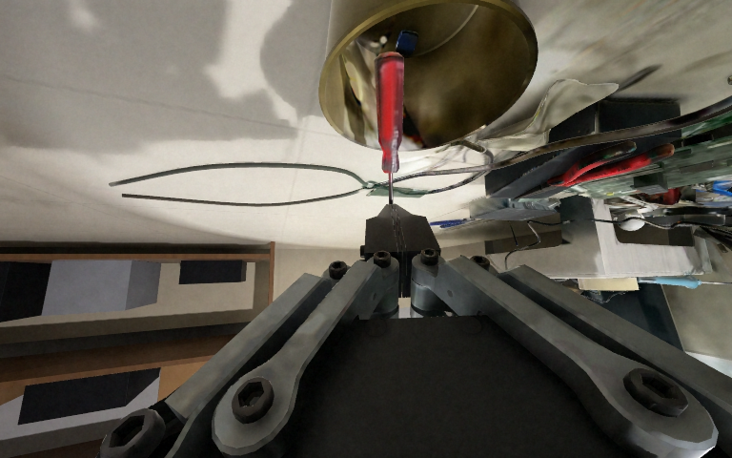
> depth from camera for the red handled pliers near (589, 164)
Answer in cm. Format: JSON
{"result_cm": 22.7}
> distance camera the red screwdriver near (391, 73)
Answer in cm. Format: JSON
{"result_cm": 10.4}
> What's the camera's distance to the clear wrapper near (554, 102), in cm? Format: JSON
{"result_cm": 20.2}
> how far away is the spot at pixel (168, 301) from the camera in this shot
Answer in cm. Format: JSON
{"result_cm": 122.7}
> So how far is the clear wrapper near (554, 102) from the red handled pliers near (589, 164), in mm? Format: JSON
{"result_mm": 74}
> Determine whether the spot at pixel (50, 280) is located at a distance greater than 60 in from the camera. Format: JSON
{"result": false}
